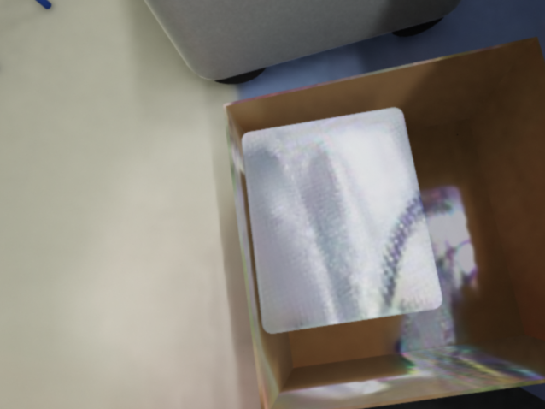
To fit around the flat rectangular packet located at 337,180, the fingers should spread 20.0cm.
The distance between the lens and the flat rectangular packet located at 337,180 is 39.5cm.
